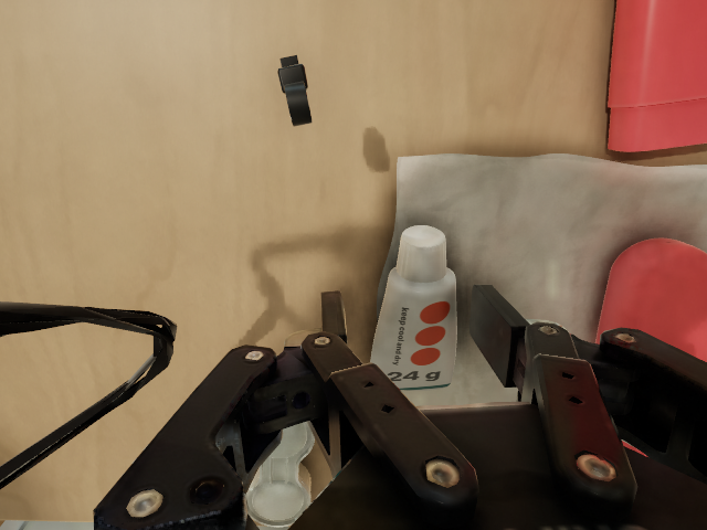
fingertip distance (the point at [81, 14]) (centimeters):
15.2
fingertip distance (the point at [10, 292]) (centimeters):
15.9
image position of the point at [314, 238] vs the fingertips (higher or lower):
higher
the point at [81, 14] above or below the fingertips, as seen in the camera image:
above
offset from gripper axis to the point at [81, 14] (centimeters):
left 11.1 and up 10.4
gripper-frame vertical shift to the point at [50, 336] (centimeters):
down 1.6
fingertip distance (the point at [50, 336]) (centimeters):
14.9
